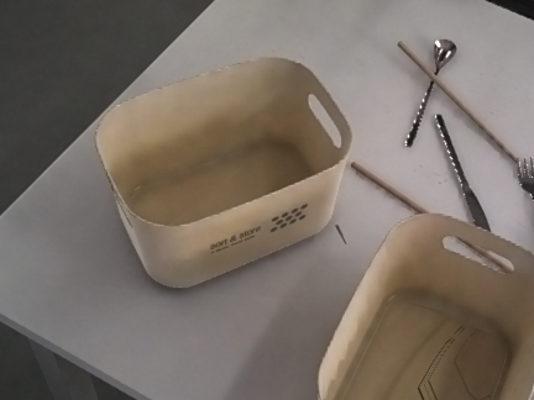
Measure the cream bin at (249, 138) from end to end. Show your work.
True span ≈ 25.9 cm
Edges: (118, 209), (345, 118)
Span in pixels = sqrt((345 - 118)^2 + (209 - 118)^2) = 245 px
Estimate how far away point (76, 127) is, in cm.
197.0
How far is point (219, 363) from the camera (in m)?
0.87
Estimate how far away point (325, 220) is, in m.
0.97
